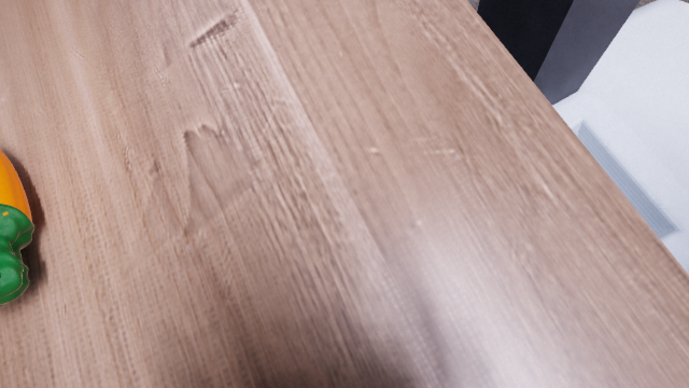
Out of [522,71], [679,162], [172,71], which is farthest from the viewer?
[679,162]

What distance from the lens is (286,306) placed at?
0.615 feet

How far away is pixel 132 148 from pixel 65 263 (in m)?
0.067

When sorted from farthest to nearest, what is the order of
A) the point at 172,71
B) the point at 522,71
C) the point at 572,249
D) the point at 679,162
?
the point at 679,162, the point at 172,71, the point at 522,71, the point at 572,249

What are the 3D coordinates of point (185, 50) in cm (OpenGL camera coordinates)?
(-9.3, 8.4, -24.5)

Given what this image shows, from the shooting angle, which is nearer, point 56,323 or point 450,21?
point 56,323

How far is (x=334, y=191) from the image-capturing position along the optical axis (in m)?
0.203

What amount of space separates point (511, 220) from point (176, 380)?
16.4 cm

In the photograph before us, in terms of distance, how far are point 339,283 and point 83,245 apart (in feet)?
0.436

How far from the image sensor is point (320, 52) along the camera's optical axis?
0.232 metres

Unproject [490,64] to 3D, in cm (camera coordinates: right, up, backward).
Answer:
(7.5, 6.7, -21.5)

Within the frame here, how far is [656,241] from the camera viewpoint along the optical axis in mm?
176

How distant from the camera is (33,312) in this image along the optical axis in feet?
0.665

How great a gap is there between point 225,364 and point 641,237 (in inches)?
7.35

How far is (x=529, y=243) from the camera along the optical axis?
0.183 meters

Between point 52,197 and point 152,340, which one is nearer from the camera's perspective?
point 152,340

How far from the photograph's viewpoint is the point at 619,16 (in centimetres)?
55.0

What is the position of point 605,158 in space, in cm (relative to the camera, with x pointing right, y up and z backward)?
(43.8, 5.9, -70.0)

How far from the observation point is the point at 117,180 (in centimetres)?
22.1

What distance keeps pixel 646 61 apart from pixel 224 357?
86.1cm

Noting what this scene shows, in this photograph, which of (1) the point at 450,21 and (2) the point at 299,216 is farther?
(1) the point at 450,21

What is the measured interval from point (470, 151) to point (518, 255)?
0.053 m

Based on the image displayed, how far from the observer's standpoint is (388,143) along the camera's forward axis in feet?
0.681
